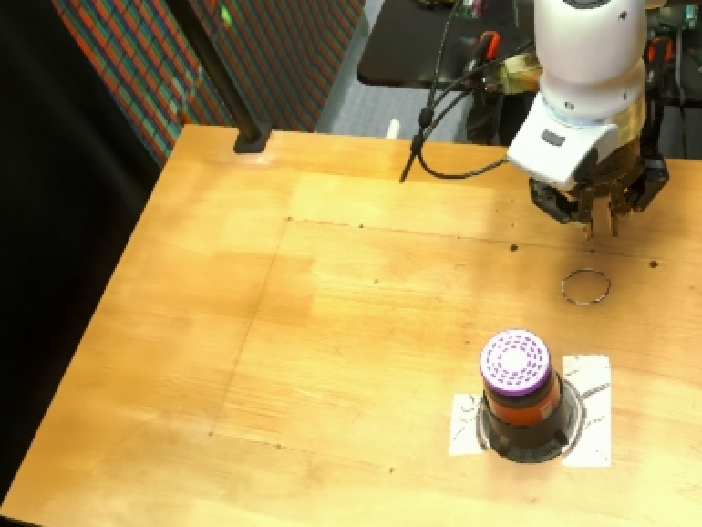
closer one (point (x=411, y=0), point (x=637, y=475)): point (x=637, y=475)
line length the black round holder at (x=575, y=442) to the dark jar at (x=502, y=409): 110 mm
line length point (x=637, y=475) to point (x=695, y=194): 349 mm
